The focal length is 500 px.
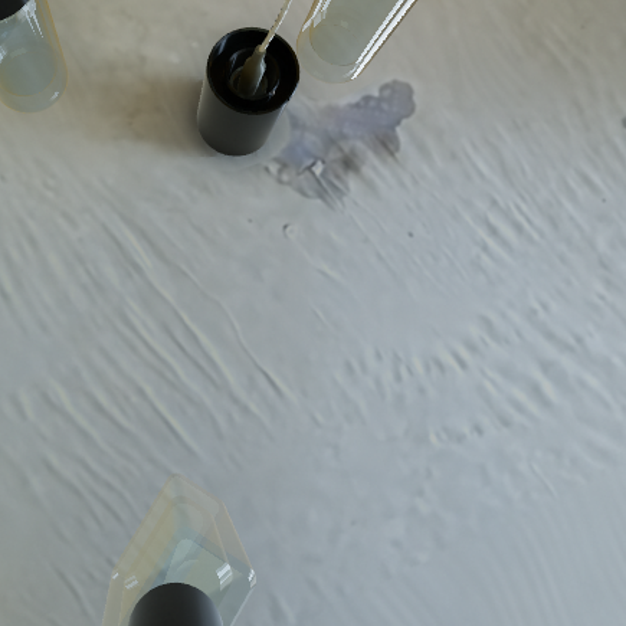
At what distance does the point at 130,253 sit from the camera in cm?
18.2

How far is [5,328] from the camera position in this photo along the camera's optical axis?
164 mm

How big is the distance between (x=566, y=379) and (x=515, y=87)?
0.12 metres

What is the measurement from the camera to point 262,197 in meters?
0.20

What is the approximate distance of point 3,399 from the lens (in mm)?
162

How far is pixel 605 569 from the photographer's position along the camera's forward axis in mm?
237

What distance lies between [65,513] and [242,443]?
0.235ft

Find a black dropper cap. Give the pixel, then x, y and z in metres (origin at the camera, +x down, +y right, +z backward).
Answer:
(229, 114), at (-0.069, -0.033, -0.166)

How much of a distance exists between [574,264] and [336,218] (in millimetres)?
98

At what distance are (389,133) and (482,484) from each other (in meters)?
0.14

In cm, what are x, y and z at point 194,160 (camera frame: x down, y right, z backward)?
(-6.3, -5.3, -19.4)

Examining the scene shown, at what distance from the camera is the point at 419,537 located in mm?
214

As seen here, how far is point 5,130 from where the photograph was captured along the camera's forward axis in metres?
0.17

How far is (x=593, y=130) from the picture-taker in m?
0.25

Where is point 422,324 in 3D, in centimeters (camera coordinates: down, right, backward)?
(0.3, 3.3, -22.1)
